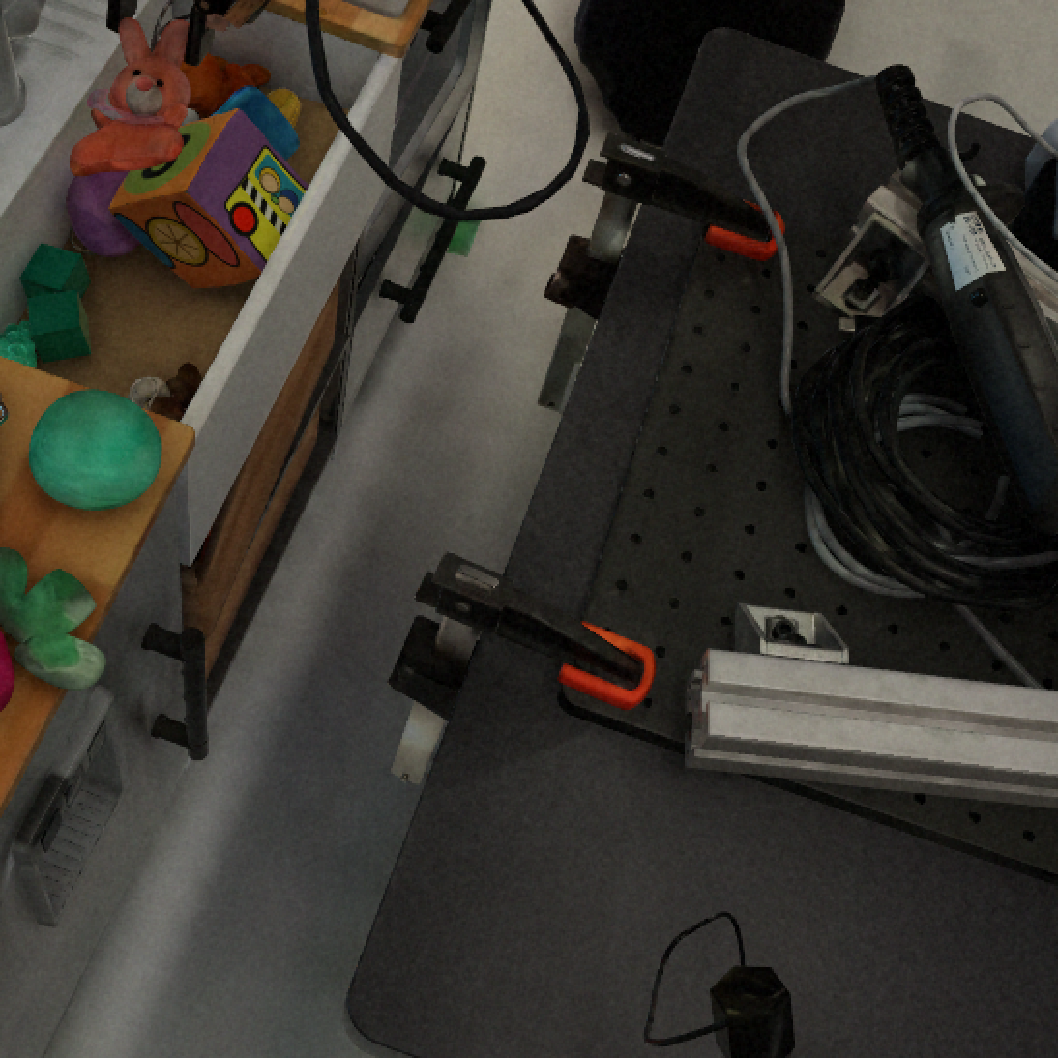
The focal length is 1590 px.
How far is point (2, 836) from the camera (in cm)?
84.6
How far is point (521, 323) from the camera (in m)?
1.682
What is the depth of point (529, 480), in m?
1.587
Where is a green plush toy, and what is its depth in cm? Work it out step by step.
Location: (120, 455)
Edge pixels: (29, 449), (162, 449)
Span in pixels = 162 − 29 = 133 px
Physical span ≈ 6.7 cm
Distance from the camera = focal length × physical span ÷ span in pixels = 1590 × 6.7 ÷ 133 = 80.1 cm
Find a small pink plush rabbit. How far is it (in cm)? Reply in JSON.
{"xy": [155, 93], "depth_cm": 78.2}
